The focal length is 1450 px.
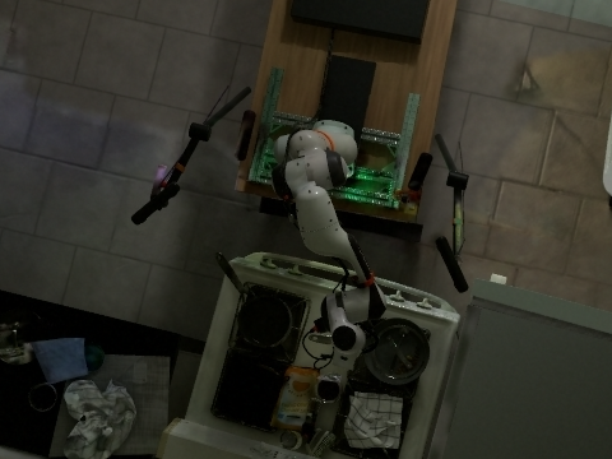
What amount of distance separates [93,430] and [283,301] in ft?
2.481

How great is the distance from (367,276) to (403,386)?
61.0 cm

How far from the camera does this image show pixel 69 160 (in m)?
5.697

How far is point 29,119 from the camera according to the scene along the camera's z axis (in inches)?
225.79

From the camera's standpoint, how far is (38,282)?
565.4 cm

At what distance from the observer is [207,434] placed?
439.9cm

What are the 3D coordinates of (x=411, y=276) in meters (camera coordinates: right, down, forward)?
(0.398, 0.176, 5.490)

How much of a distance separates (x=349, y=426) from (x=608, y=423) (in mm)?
901

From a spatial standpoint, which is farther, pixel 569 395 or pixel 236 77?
pixel 236 77

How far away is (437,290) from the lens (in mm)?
5472

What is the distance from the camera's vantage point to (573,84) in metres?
5.503

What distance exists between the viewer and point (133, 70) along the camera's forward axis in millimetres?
5710

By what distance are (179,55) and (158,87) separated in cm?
14.9

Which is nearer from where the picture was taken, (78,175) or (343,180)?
(343,180)

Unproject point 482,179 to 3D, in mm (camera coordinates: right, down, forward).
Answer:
(671, -191, 5501)

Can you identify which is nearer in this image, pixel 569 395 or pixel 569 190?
pixel 569 395

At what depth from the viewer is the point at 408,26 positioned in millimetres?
4754
